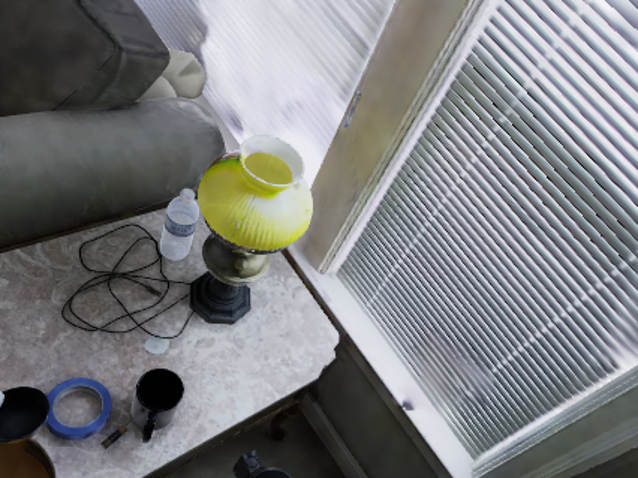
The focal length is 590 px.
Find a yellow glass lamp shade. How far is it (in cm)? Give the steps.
Location: (256, 188)
Edges: (241, 143), (268, 250)
Size in pixels = √((268 − 241)² + (250 − 143)²) = 110 px
Actual size ≈ 18.1 cm
Distance from the camera = focal length × actual size ÷ size in pixels = 590 × 18.1 ÷ 110 = 97.1 cm
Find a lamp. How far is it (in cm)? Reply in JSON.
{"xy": [225, 271], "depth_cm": 112.9}
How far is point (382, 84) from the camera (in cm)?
113.6
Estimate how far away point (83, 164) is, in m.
1.21
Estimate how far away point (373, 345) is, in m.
1.46
